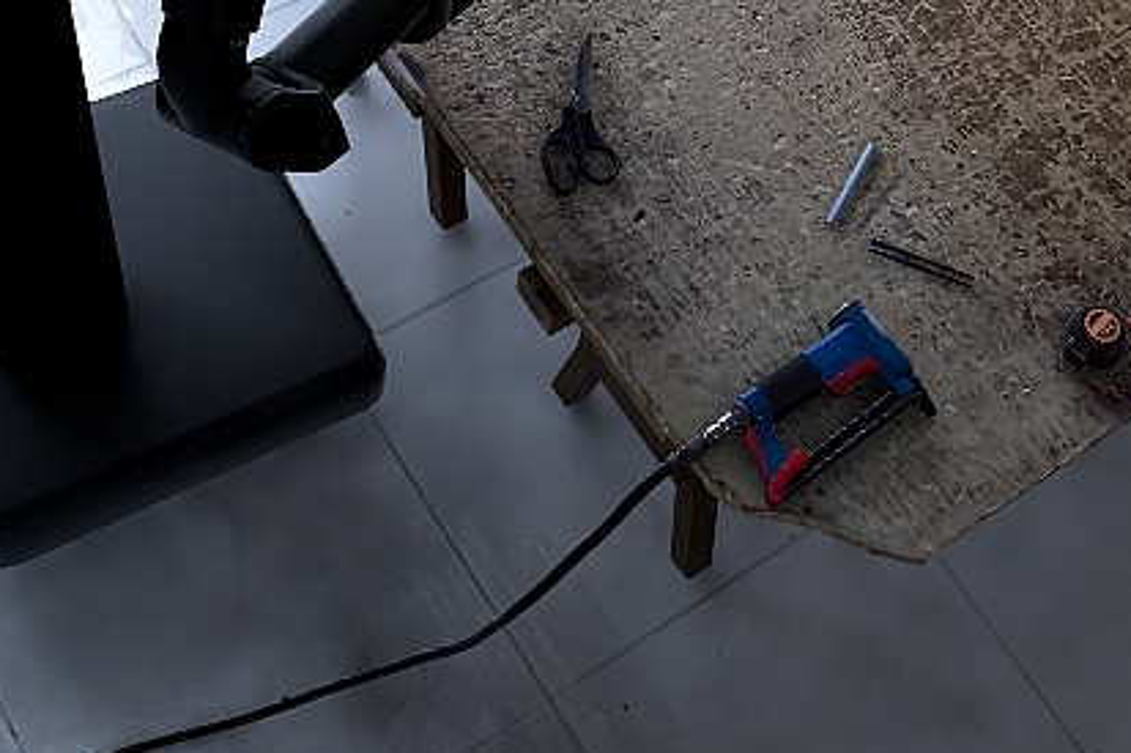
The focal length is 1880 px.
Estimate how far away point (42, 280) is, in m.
2.32
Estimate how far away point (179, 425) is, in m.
2.44
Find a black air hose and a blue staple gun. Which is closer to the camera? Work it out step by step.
Black air hose: pixel (297, 702), depth ~ 241.5 cm
Blue staple gun: pixel (839, 362), depth ~ 192.6 cm
Comparison: 192.6 < 241.5
Answer: blue staple gun
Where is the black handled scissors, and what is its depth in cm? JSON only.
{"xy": [576, 116], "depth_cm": 205.9}
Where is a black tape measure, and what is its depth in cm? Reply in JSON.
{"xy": [1096, 343], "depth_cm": 199.0}
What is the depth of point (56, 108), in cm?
206.5
